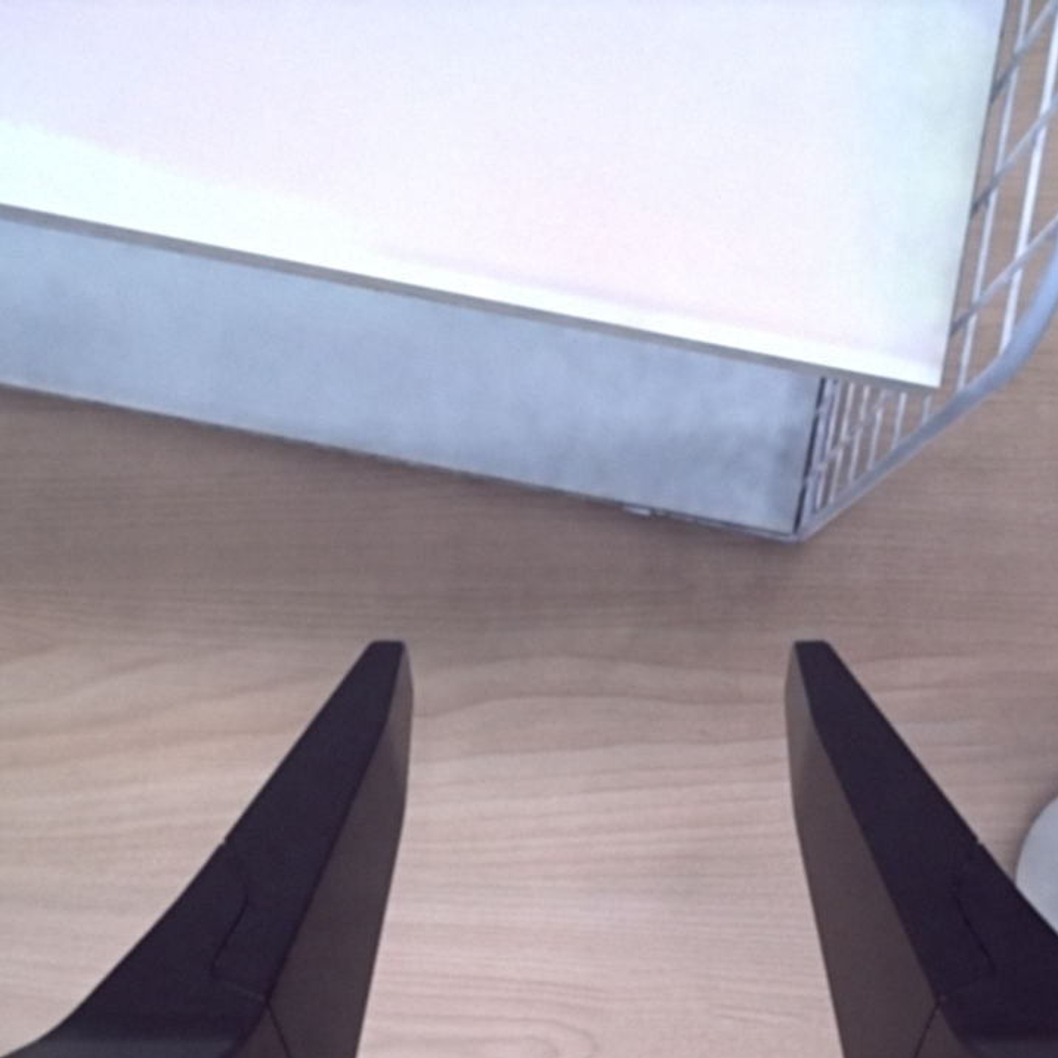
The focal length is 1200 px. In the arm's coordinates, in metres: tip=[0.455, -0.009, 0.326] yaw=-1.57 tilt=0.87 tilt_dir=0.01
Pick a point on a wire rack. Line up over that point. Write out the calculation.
Wire rack: pixel (476, 203)
Spot straight below the gripper: (602, 691)
Gap right in the image ≈ -0.023 m
Gap up in the image ≈ 0.089 m
Image right, in the arm's axes = (cos(yaw), sin(yaw)) = (cos(-1.57), sin(-1.57)) = (0.001, -1.000)
Image up, in the arm's axes = (-sin(yaw), cos(yaw)) = (1.000, 0.001)
Move = gap right * image right + gap up * image up = -0.023 * (0.001, -1.000) + 0.089 * (1.000, 0.001) = (0.089, 0.023) m
Target = tip + move = (0.455, -0.009) + (0.089, 0.023) = (0.544, 0.014) m
Distance to move = sqrt(0.089^2 + 0.023^2) = 0.092 m
Lined up before the move (within 0.02 m)? 0.092 >= 0.02, so no
